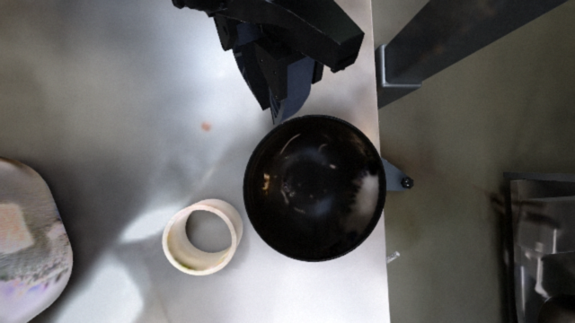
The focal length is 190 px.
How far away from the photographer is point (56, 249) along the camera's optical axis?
9.77 inches

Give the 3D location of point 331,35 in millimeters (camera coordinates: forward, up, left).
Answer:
(83, 55, -19)

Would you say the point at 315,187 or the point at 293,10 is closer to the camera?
the point at 293,10

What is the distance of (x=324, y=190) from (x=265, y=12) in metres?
0.242

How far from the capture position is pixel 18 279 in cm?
20.6

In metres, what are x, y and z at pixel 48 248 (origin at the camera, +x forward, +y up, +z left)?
(0.241, -0.108, 0.300)

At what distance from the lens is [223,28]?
14.4 cm

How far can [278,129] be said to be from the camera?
0.228 m

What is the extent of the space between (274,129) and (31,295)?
0.334 m

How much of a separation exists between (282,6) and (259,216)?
0.692 feet

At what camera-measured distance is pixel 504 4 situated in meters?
0.251

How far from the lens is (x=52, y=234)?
0.250 metres

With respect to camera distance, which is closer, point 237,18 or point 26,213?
point 237,18

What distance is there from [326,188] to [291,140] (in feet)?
0.308

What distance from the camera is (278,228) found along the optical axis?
0.845 feet

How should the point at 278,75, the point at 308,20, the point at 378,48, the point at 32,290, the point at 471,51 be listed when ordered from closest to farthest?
the point at 308,20 → the point at 278,75 → the point at 32,290 → the point at 471,51 → the point at 378,48

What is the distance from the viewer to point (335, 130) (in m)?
0.253
